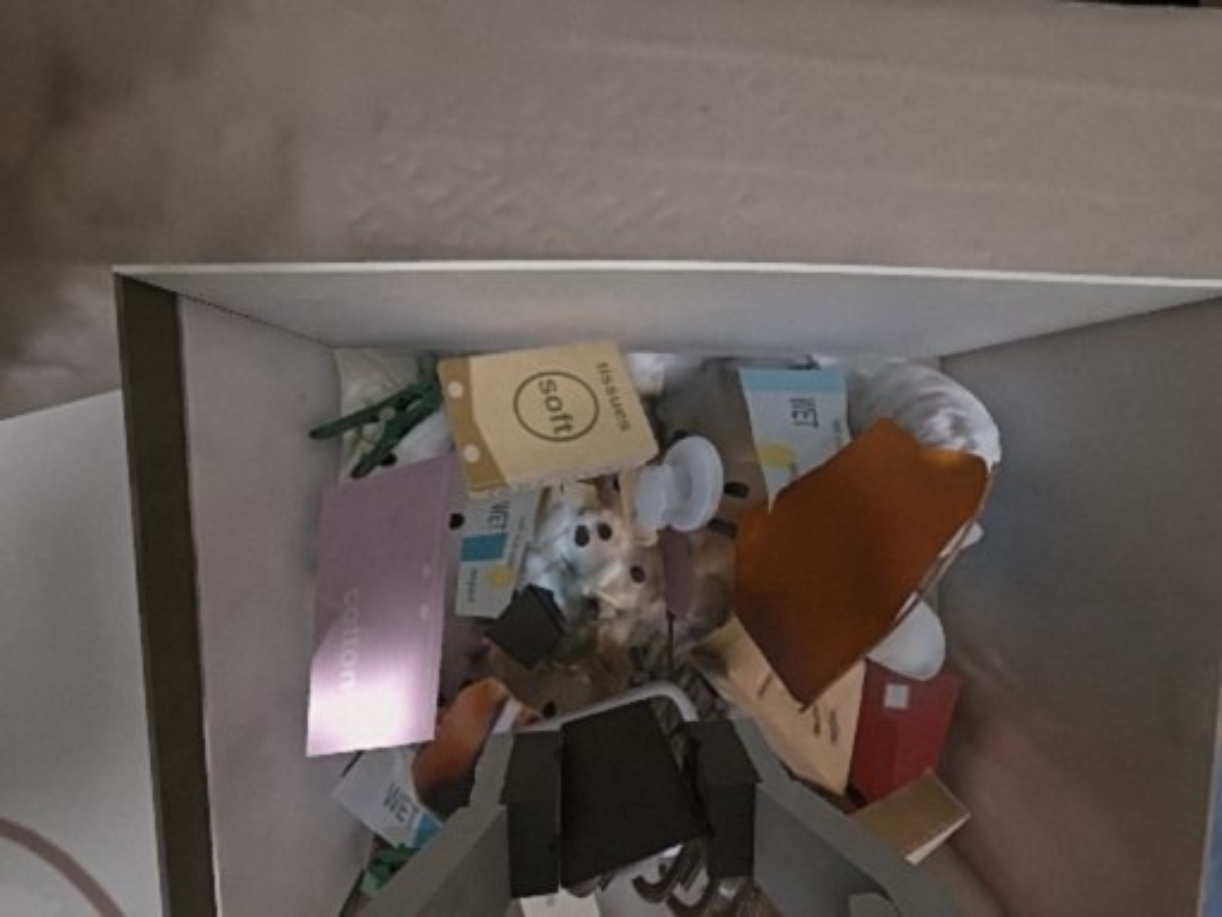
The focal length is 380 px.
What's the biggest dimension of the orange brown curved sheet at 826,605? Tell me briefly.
The estimated length of the orange brown curved sheet at 826,605 is 4.4 inches.

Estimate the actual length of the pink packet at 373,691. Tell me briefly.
End to end, the pink packet at 373,691 spans about 4.2 inches.

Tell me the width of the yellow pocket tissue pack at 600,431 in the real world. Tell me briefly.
The real width of the yellow pocket tissue pack at 600,431 is roughly 2.9 inches.

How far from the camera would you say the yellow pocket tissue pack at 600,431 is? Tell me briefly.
The yellow pocket tissue pack at 600,431 has a depth from the camera of 6.0 inches.

